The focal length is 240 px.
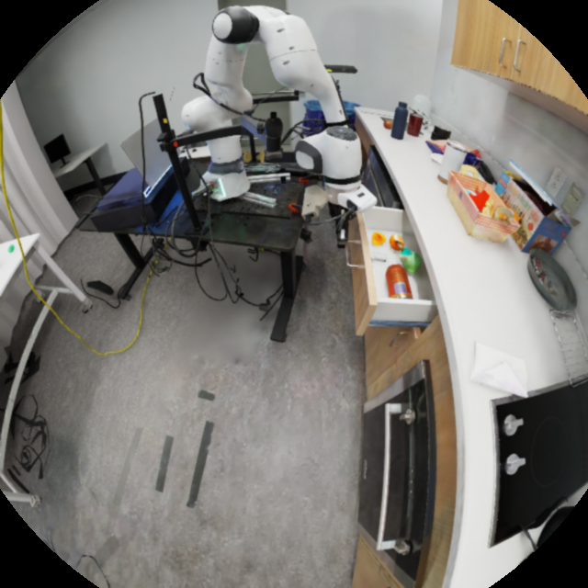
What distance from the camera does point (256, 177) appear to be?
36.46 inches

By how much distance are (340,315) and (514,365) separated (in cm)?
110.3

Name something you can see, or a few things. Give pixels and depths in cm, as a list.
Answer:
- orange-red drink container (399,279): 60.5 cm
- white paper (503,378): 32.7 cm
- toy food cardboard box (542,229): 45.5 cm
- oven door (386,467): 49.6 cm
- checkered basket (506,227): 49.4 cm
- navy blue water bottle (402,121): 95.0 cm

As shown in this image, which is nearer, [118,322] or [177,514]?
[177,514]

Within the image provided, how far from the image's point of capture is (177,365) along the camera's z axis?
1.26m

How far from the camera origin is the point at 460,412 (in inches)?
12.74

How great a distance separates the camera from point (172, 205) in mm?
911

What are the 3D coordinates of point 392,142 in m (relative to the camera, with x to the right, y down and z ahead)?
(0.503, -0.770, 1.001)

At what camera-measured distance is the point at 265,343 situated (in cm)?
134.1

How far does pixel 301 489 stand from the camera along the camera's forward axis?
0.88m

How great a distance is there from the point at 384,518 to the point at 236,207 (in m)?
1.10

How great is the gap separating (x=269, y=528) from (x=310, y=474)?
0.36 metres

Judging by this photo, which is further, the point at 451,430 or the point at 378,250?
the point at 378,250

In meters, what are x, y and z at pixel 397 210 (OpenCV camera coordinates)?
(0.352, -0.283, 0.743)

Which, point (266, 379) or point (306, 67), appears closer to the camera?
point (306, 67)

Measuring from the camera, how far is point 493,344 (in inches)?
15.11

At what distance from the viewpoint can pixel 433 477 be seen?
1.161 ft

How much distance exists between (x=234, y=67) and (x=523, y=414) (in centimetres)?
105.8
